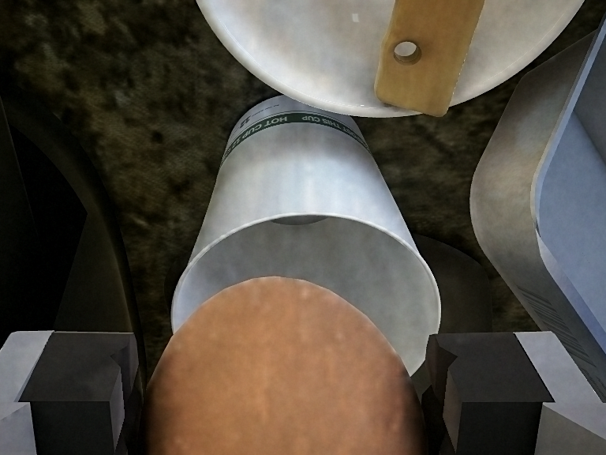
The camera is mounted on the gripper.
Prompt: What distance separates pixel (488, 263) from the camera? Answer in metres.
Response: 0.383

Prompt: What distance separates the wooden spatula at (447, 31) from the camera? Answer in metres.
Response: 0.242

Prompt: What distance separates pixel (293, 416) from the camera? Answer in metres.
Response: 0.083

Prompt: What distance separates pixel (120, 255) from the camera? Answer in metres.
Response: 0.357

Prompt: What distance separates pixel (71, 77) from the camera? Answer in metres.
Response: 0.320

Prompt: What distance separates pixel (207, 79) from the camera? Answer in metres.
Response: 0.323

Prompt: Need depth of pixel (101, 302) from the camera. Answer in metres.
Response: 0.301

